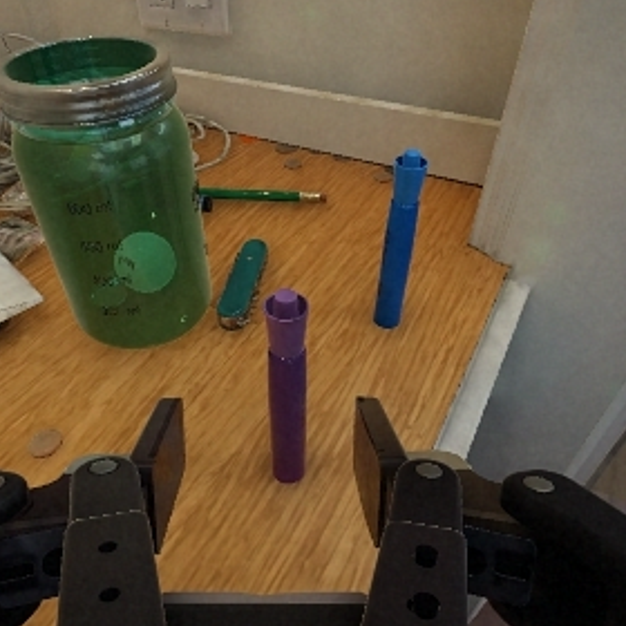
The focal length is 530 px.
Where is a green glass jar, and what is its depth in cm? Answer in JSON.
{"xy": [144, 258], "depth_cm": 29.2}
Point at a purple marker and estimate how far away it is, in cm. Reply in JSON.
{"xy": [291, 390], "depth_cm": 22.3}
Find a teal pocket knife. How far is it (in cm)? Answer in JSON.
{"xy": [249, 267], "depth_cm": 38.6}
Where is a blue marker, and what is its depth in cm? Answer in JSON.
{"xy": [387, 302], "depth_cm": 34.2}
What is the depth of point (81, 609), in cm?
6.1
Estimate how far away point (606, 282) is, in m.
0.373
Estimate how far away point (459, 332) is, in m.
0.353
